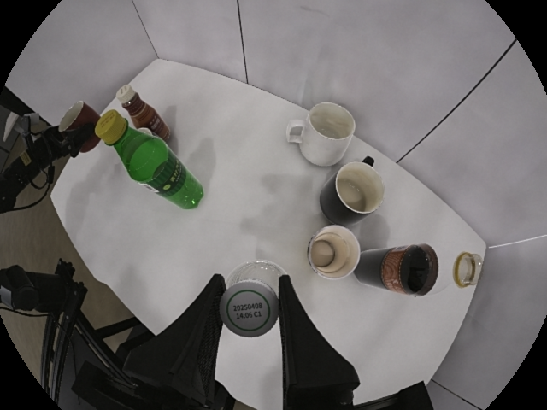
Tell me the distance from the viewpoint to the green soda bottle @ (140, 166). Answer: Approximately 0.187 metres.
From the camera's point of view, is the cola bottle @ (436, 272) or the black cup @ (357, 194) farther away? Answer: The black cup.
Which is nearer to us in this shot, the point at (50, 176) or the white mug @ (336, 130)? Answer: The point at (50, 176).
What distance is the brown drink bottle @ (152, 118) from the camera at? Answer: Approximately 0.325 metres.
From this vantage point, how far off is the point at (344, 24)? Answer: Approximately 0.198 metres.
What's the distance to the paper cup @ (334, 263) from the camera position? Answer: Approximately 0.315 metres.
